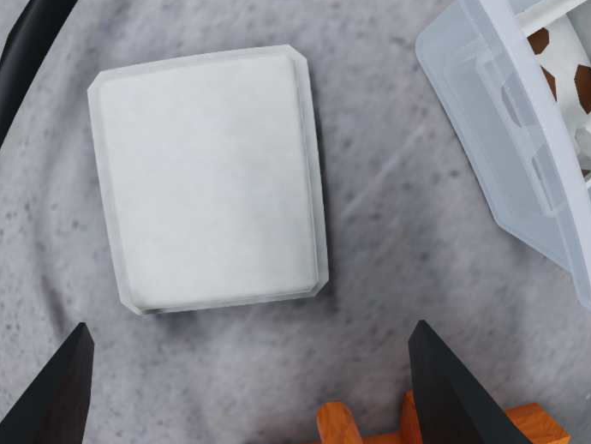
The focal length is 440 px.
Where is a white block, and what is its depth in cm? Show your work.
Position in the image: (241, 140)
Opposite edges: (194, 54), (225, 306)
Span in pixels = √((225 − 194)² + (306 − 54)²) = 254 px
Physical span ≈ 7.7 cm
Depth = focal length × physical span ÷ span in pixels = 440 × 7.7 ÷ 254 = 13.3 cm
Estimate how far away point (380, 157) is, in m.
0.15
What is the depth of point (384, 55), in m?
0.14
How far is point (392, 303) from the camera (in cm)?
16.1
